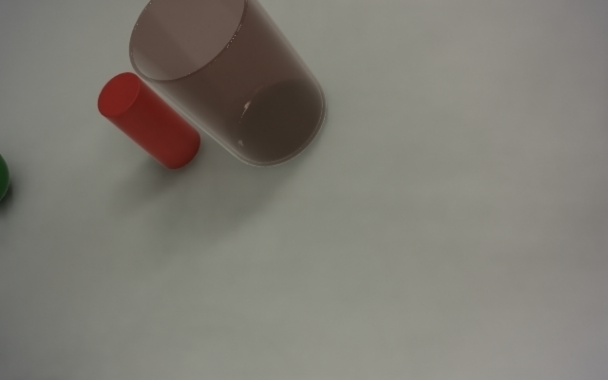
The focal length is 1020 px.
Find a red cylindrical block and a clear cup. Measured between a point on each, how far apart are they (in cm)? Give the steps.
Red cylindrical block: pixel (128, 99), depth ≈ 52.7 cm
Clear cup: pixel (275, 96), depth ≈ 49.3 cm
Gap across the image ≈ 7.7 cm
Depth gap = 52.7 − 49.3 = 3.4 cm
Distance = √(gap across the image² + depth gap²) = √(7.7² + 3.4²) = 8.4 cm
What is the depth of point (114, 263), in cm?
56.0
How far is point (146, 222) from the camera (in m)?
0.563
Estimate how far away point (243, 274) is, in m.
0.513
